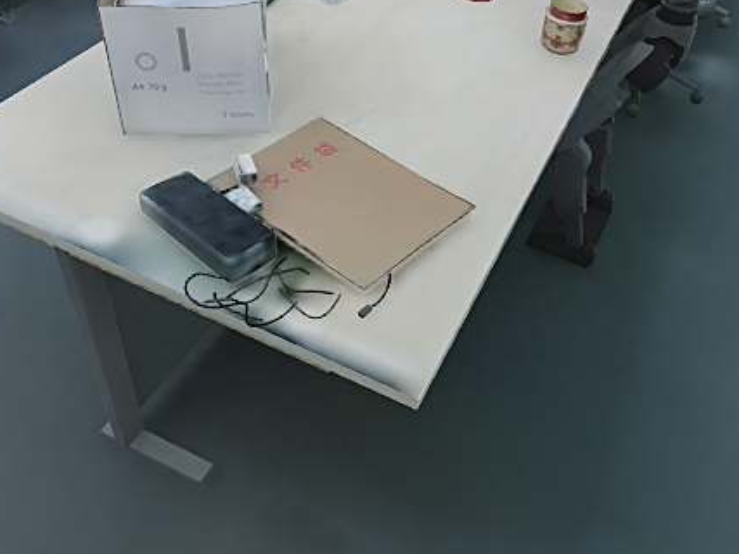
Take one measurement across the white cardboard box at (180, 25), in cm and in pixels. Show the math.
Real size ≈ 23.4 cm
Edge pixels: (102, 29), (266, 22)
Size in the image = √((266 − 102)² + (29 − 22)²) = 164 px
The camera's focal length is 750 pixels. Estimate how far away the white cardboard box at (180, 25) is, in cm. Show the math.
Distance = focal length × real size ÷ size in the image = 750 × 23.4 ÷ 164 = 107.0 cm
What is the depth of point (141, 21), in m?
1.079
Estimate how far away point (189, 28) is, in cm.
109.9
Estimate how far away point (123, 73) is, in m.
1.134
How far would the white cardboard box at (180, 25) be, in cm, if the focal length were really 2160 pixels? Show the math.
Distance = focal length × real size ÷ size in the image = 2160 × 23.4 ÷ 164 = 308.2 cm
